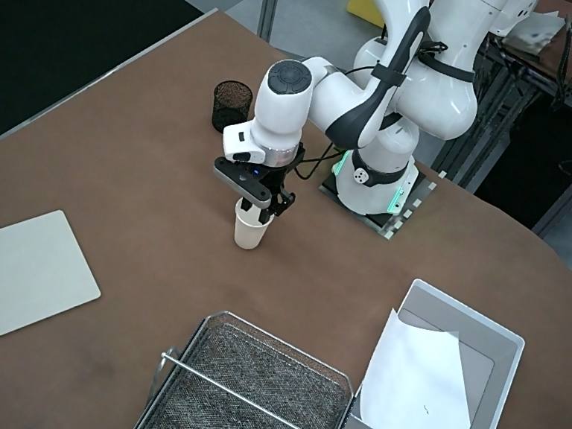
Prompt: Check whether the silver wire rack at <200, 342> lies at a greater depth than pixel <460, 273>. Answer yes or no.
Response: No

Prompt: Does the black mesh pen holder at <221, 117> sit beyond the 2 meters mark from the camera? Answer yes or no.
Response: No

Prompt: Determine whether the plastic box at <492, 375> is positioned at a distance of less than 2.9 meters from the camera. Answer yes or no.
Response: Yes

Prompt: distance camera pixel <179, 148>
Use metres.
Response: Pixel <179, 148> sits about 1.48 meters away.

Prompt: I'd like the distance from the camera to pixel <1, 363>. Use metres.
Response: Approximately 1.13 meters.

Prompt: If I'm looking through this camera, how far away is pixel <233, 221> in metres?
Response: About 1.39 meters from the camera.

